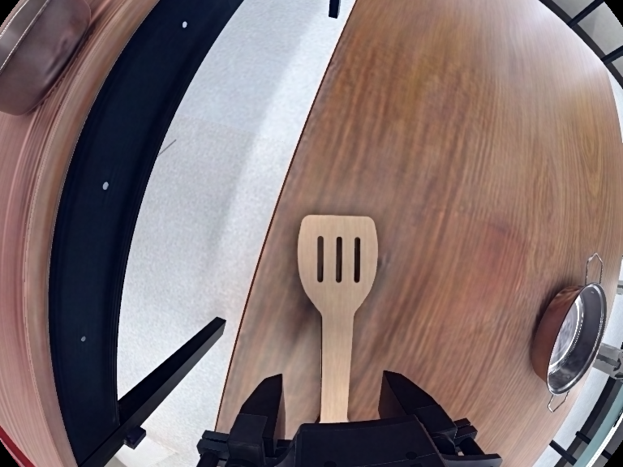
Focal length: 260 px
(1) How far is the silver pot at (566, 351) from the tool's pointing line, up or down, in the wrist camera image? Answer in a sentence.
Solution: The gripper-frame vertical offset from the gripper line to the silver pot at (566, 351) comes out to 3.6 cm down.
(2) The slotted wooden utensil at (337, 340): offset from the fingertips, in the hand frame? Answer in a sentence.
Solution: I can touch the slotted wooden utensil with my fingertips by moving 0.3 cm to the right, 1.8 cm up and 2.5 cm forward.
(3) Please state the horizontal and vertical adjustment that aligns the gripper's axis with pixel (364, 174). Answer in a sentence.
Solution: The gripper should go 2.0 cm to the right and 11.2 cm up.
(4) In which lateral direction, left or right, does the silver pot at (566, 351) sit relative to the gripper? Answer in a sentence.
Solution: Compared with the jaws, the silver pot at (566, 351) is off to the right.
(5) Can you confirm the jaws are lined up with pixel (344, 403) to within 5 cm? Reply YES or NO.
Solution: YES
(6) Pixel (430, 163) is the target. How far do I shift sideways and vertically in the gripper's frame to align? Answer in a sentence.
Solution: Move the gripper 6.3 cm to the right and 12.2 cm up.
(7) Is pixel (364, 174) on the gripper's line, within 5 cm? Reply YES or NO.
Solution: NO
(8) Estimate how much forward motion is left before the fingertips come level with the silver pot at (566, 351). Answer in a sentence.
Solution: The remaining forward travel before the fingers are even with the silver pot at (566, 351) is 3.3 cm.
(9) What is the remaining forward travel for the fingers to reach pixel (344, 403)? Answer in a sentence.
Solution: Only counting the approach direction, pixel (344, 403) is forward of the fingertip plane by 2.6 cm.
